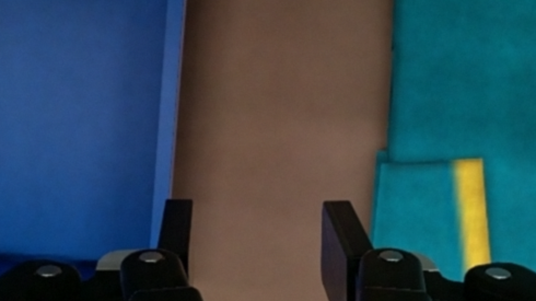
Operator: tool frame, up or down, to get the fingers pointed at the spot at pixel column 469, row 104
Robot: Down
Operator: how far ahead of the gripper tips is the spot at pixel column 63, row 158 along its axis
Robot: ~24.7 centimetres
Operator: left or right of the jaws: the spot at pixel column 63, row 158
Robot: Left
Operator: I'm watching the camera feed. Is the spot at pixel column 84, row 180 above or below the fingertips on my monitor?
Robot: Above
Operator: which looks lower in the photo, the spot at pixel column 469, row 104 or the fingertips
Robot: The fingertips
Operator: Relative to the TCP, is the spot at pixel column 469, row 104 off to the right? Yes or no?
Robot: Yes
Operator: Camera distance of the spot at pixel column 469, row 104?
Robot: ~44.4 centimetres
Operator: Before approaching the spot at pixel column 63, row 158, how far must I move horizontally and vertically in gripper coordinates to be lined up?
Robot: 9.8 centimetres left and 4.8 centimetres down
